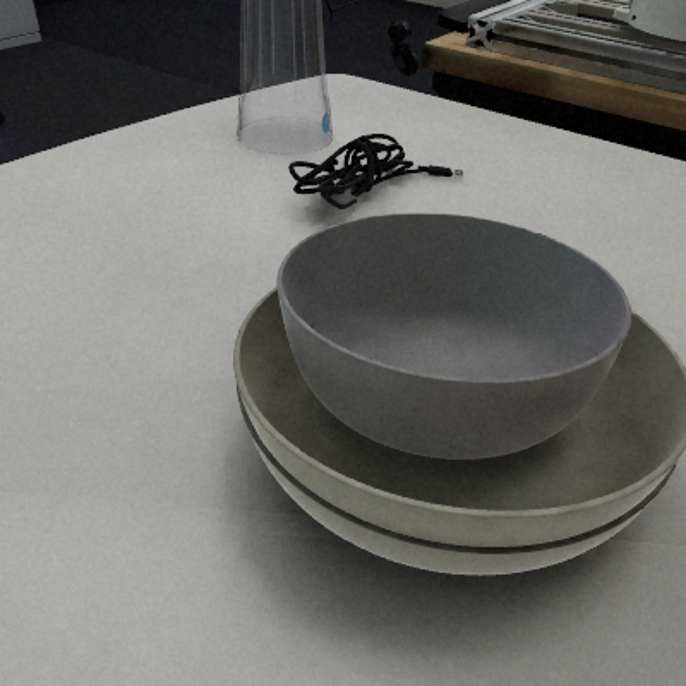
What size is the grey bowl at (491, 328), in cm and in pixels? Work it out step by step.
Actual size ≈ 15.5 cm
Edges: (288, 336), (625, 336)
Apparent size = 625 − 288 = 337 px
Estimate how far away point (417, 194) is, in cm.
58.3
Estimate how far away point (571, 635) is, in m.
0.266
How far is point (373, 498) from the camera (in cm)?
23.7
